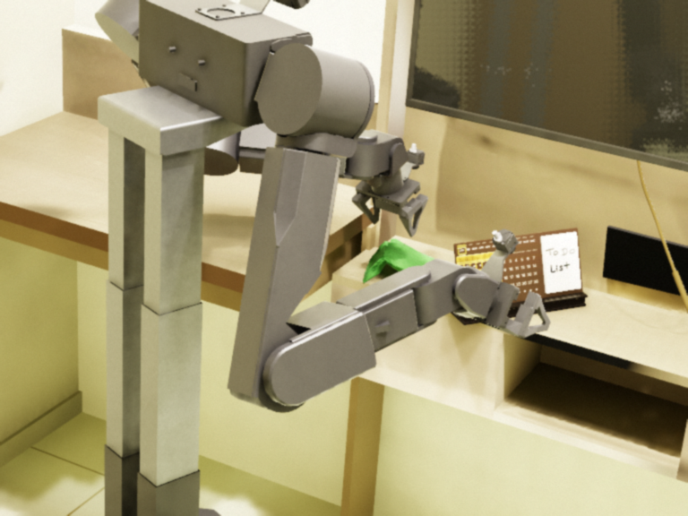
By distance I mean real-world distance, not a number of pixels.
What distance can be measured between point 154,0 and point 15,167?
88.5 centimetres

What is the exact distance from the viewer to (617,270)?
8.704 ft

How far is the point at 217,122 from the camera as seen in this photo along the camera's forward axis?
6.521ft

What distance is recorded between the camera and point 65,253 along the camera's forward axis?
9.229 feet

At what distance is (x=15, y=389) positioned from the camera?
10.710 ft

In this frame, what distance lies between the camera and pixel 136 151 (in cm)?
204.9

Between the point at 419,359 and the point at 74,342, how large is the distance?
108.1 cm

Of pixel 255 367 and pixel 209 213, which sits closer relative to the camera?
pixel 255 367

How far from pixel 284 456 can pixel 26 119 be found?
92.5cm

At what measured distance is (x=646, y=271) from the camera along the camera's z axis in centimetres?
262.6

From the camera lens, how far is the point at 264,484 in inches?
129.20

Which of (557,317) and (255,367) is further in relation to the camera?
(557,317)

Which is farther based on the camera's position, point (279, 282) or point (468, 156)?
point (468, 156)

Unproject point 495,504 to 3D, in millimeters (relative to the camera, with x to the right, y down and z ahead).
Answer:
(314, 510, 3019)

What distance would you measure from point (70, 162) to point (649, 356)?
1189mm

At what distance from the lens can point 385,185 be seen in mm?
2569

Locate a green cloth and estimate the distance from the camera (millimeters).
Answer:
(391, 256), 2665 millimeters

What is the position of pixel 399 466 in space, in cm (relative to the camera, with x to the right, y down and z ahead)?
(11.7, 44.3, 310.5)
